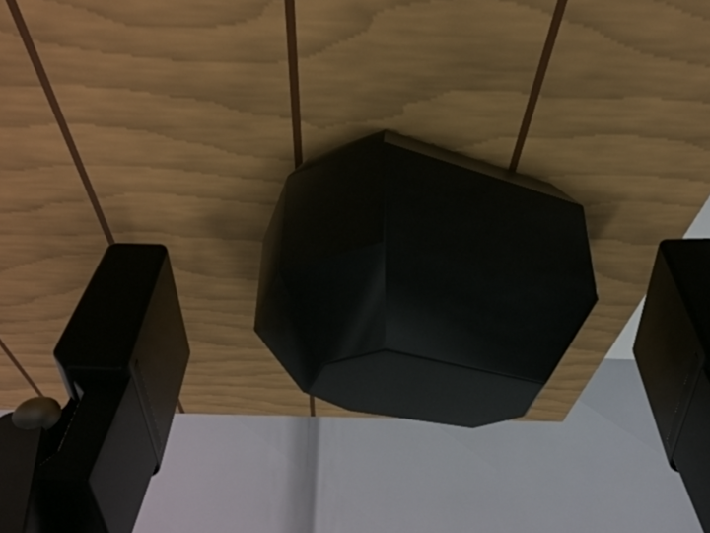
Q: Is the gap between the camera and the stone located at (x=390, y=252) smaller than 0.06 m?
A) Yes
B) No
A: B
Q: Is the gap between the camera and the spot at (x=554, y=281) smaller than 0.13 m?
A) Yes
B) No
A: A
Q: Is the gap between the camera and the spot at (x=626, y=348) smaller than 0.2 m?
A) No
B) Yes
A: A
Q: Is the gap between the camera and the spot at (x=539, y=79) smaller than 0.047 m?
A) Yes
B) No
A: B
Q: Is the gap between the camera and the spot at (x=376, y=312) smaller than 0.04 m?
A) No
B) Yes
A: A
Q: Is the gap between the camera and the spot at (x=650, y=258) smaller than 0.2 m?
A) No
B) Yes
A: B
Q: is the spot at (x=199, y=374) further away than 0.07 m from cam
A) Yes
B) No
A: A
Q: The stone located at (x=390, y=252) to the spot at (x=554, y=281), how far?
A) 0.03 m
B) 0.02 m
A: B
